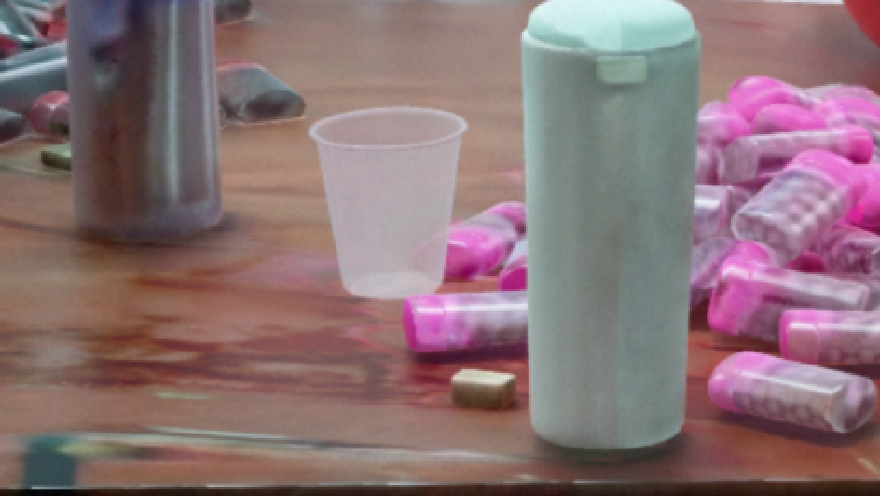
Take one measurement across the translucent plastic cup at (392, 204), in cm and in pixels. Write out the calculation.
True size ~ 5.5 cm
Edge pixels: (328, 204), (453, 204)
Apparent size = 453 - 328 = 125 px
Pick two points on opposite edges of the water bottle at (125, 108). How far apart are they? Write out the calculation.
True size ~ 6.8 cm
Edge pixels: (69, 110), (219, 105)
Apparent size = sqrt((219 - 69)**2 + (110 - 105)**2) = 150 px
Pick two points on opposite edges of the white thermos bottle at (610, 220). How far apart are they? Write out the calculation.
True size ~ 6.6 cm
Edge pixels: (525, 220), (693, 220)
Apparent size = 693 - 525 = 168 px
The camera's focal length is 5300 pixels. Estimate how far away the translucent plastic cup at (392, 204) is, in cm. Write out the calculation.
Depth = focal length * true size / apparent size = 5300 * 5.5 / 125 = 233.2 cm
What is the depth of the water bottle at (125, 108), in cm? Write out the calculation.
Depth = focal length * true size / apparent size = 5300 * 6.8 / 150 = 240.3 cm
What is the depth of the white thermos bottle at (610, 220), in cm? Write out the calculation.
Depth = focal length * true size / apparent size = 5300 * 6.6 / 168 = 208.2 cm
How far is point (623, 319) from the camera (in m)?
2.101
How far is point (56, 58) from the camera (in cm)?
263.9
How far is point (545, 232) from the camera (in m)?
2.099
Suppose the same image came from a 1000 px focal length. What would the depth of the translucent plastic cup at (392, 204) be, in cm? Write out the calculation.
Depth = focal length * true size / apparent size = 1000 * 5.5 / 125 = 44.0 cm
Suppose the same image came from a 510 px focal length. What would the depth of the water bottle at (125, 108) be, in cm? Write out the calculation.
Depth = focal length * true size / apparent size = 510 * 6.8 / 150 = 23.1 cm
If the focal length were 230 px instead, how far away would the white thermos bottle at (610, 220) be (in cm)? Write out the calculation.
Depth = focal length * true size / apparent size = 230 * 6.6 / 168 = 9.0 cm
